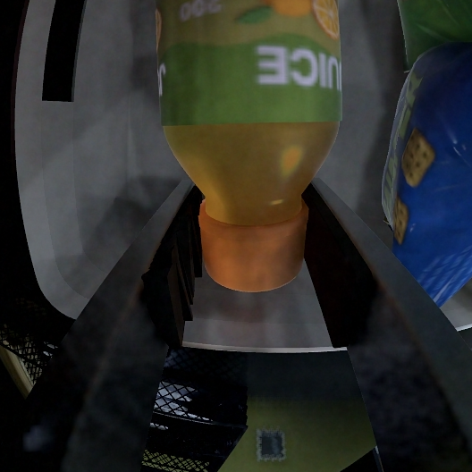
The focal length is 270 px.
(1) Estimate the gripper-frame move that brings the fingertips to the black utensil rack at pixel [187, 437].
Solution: 72mm left; 342mm down; 31mm forward
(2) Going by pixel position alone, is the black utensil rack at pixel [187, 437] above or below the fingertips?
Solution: Below
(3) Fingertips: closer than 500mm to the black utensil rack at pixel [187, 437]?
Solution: Yes
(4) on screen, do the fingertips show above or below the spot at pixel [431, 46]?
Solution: Below
